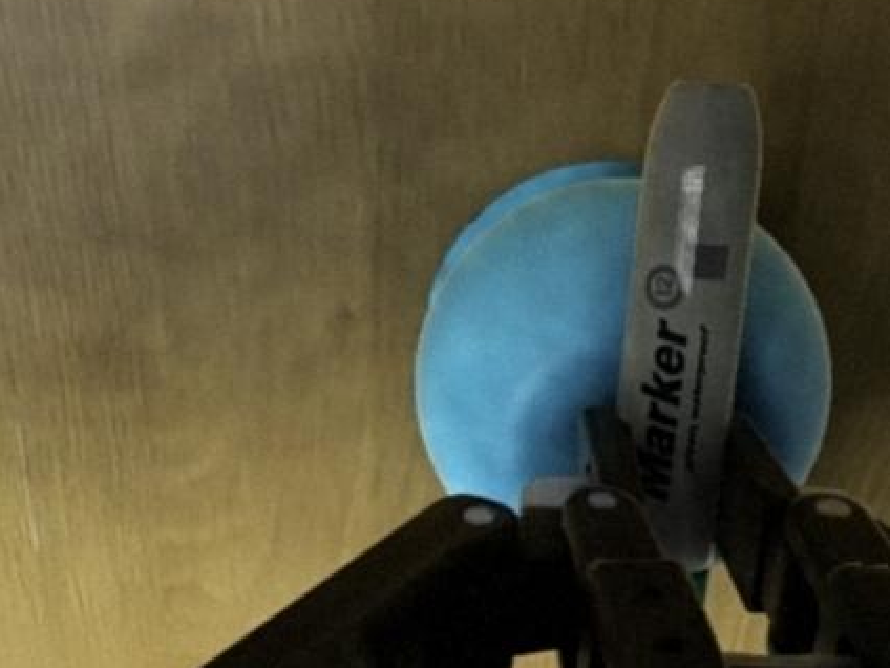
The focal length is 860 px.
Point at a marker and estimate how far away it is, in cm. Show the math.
Location: (679, 244)
Opposite edges: (625, 317), (740, 331)
Apparent size = √((740 − 625)² + (331 − 317)²) = 116 px
True size ≈ 2.0 cm
Distance = focal length × true size ÷ apparent size = 860 × 2.0 ÷ 116 = 14.8 cm
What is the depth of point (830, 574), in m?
0.109
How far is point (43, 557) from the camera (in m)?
0.272
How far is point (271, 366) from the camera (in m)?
0.250
